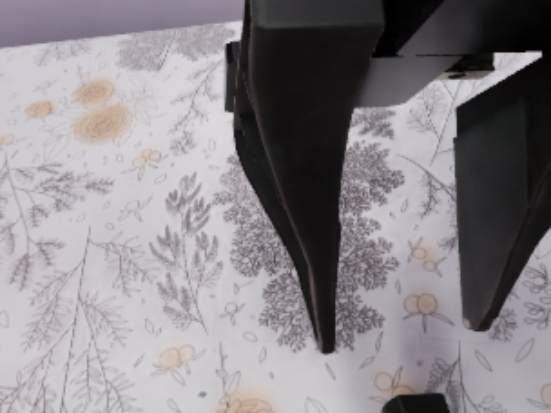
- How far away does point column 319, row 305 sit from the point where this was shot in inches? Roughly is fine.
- roughly 6 inches
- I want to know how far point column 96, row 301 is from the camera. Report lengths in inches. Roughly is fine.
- roughly 11 inches
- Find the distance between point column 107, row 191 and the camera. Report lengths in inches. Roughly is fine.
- roughly 13 inches
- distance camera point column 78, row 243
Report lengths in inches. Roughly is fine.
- roughly 12 inches
